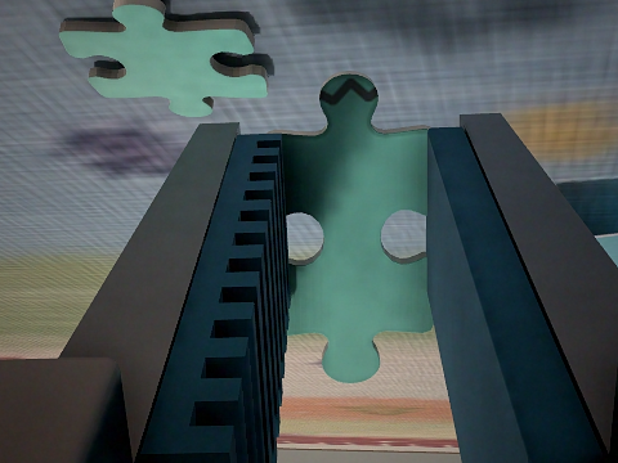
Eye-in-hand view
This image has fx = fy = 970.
### Okay, pixel 1,109 versus pixel 62,440: which one's closer to the camera?
A) pixel 62,440 B) pixel 1,109
A

### Which is the more distant of pixel 495,80 and pixel 157,224?
A) pixel 157,224 B) pixel 495,80
B

### Please report the distance between the lens and pixel 483,181.
A) 12.3 cm B) 37.6 cm C) 21.5 cm D) 7.0 cm
D

### Is pixel 153,147 more than 30 cm from where the picture was taken?
A) Yes B) No
B

### Give me the range from the camera to pixel 614,143.
A) 24.8 cm B) 13.1 cm
B

### Calculate the distance from pixel 495,80 to pixel 614,143.
A) 1.2 cm B) 5.8 cm C) 0.6 cm D) 2.7 cm
D

